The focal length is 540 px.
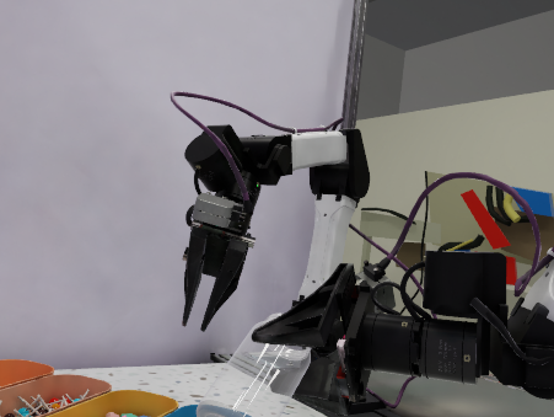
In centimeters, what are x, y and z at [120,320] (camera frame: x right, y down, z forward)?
(-30.9, 22.1, 105.8)

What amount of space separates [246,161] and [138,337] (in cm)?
53.1

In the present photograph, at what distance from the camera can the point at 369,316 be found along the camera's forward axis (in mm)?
536

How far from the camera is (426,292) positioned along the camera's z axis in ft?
1.68

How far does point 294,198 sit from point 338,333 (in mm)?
453

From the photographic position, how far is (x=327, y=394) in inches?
21.58

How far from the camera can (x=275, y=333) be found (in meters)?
0.53

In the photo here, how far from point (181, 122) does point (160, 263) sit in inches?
11.67

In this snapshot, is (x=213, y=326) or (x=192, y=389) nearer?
(x=192, y=389)

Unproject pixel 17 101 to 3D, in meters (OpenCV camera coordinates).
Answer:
(-0.457, -0.188, 0.945)

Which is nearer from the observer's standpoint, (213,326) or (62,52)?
(62,52)

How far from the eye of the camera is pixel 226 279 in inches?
25.75

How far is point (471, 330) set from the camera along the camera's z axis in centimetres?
49.3

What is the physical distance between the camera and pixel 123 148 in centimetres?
105.6

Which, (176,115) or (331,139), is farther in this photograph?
(176,115)

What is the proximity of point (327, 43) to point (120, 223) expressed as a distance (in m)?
0.68

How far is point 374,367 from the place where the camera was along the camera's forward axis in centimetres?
52.4

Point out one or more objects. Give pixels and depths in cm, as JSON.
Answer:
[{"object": "clear jar", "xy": [227, 409], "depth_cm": 47.0}]
